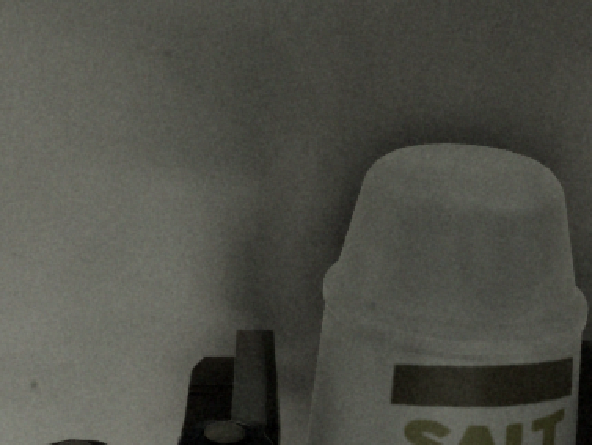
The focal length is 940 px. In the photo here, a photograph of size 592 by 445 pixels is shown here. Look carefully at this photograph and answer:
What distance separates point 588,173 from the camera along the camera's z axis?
16.5 cm

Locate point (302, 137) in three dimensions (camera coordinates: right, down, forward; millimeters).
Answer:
(1, -14, 161)

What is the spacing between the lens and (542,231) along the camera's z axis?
0.133m

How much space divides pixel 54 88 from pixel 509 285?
0.264ft

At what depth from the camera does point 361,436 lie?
13.9cm

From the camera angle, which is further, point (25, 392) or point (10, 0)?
point (25, 392)

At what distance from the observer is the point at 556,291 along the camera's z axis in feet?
0.445

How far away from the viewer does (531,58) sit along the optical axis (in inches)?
6.21

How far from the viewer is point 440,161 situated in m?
0.140

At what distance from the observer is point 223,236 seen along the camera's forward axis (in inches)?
6.57

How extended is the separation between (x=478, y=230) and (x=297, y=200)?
0.141ft

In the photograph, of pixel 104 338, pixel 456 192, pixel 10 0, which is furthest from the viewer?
pixel 104 338

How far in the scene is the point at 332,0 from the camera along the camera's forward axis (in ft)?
0.502

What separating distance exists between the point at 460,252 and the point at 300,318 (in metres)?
0.050

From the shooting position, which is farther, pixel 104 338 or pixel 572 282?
pixel 104 338

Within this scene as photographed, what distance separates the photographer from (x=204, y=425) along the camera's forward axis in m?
0.122

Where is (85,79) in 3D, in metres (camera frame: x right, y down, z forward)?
(-0.035, -0.024, 0.156)

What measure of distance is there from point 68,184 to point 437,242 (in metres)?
0.068

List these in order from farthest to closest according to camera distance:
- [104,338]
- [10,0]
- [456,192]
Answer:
1. [104,338]
2. [10,0]
3. [456,192]

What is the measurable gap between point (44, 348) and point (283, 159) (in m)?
0.058

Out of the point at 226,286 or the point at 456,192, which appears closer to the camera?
the point at 456,192

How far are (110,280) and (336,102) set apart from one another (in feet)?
0.170

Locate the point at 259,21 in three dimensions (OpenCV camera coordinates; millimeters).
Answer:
(-6, -33, 154)
